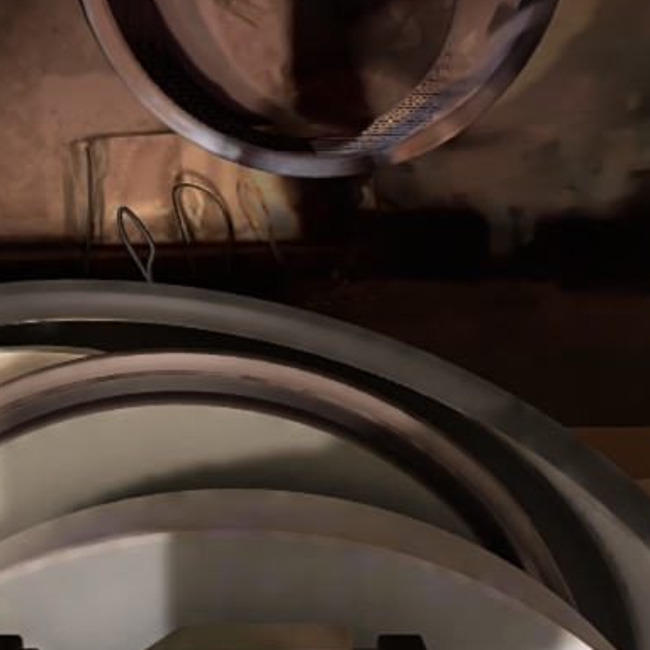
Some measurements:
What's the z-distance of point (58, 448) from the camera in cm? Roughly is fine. 10cm.
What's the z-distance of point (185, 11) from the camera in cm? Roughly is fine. 92cm.
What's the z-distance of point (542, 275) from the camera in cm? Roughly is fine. 106cm.
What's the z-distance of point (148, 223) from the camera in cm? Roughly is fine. 98cm.
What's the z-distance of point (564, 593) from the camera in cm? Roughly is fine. 11cm.
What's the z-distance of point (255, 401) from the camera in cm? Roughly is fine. 11cm.
